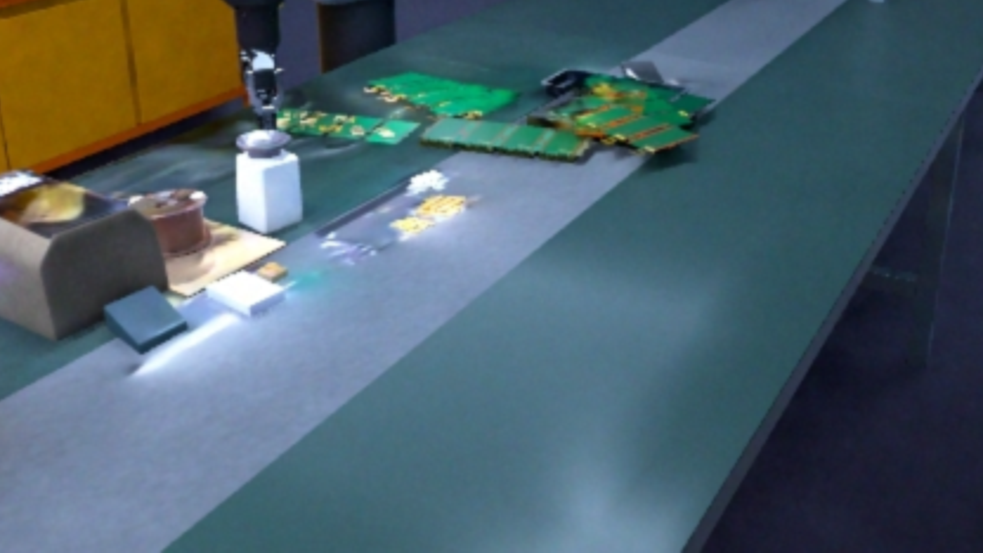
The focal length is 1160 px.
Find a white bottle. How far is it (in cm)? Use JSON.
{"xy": [261, 197], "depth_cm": 116.6}
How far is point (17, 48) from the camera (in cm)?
296.2
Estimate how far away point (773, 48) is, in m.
1.873
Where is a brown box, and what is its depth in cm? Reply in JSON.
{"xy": [48, 282], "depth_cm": 95.9}
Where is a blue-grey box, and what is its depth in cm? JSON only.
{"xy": [154, 315], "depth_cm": 100.0}
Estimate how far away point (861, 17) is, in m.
2.070
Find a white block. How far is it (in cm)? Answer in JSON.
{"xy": [244, 298], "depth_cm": 103.3}
